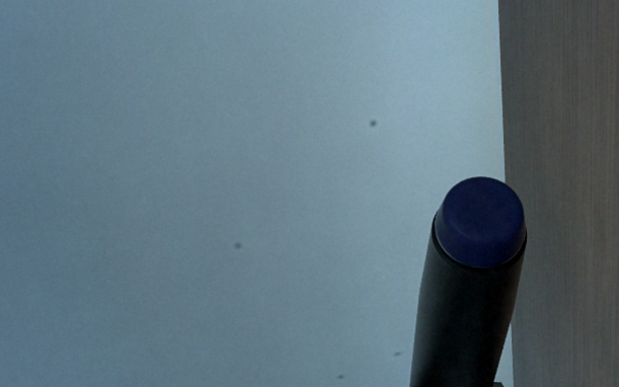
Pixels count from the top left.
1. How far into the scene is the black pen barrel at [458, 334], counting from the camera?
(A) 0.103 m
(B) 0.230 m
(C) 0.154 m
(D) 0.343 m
(A) 0.103 m
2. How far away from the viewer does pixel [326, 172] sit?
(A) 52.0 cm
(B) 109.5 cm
(A) 52.0 cm
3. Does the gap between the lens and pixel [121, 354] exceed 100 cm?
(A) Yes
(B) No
(B) No
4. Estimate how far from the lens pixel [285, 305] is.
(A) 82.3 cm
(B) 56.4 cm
(B) 56.4 cm
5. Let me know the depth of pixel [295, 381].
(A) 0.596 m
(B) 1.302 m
(A) 0.596 m
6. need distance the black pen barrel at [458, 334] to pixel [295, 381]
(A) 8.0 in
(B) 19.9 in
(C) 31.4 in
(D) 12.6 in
(B) 19.9 in
